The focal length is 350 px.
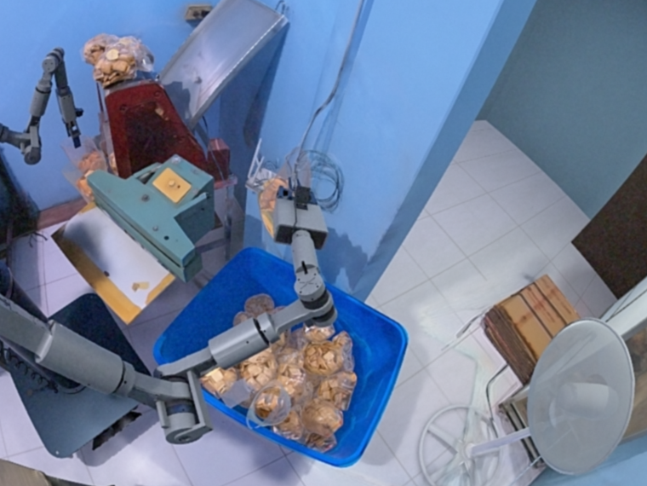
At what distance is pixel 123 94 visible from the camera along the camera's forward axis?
2.734 ft

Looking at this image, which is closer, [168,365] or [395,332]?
[168,365]

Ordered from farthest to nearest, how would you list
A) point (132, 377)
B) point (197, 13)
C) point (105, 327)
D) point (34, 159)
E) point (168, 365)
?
1. point (197, 13)
2. point (105, 327)
3. point (34, 159)
4. point (168, 365)
5. point (132, 377)

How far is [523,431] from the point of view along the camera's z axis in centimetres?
103.0

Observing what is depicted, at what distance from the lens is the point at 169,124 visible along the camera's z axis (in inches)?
40.06

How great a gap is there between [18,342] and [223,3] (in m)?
1.491

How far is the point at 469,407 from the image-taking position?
1.482 metres

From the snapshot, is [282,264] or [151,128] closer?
[151,128]

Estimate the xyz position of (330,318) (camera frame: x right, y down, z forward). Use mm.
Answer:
(12, 125, 562)

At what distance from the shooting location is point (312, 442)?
1014mm

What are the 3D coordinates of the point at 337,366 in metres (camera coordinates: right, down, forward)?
(0.049, 0.437, 1.172)

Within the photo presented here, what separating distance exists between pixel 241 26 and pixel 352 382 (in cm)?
140.2

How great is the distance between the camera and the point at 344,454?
2.965 feet

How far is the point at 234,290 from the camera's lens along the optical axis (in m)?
1.307

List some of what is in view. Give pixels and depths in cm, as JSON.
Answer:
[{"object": "clear snack bag", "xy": [269, 400], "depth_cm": 95.5}, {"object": "leaning metal tray", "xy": [209, 45], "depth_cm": 119.2}]

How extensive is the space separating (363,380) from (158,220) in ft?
3.093

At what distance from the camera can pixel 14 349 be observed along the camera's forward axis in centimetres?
65.1

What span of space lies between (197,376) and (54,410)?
92.7cm
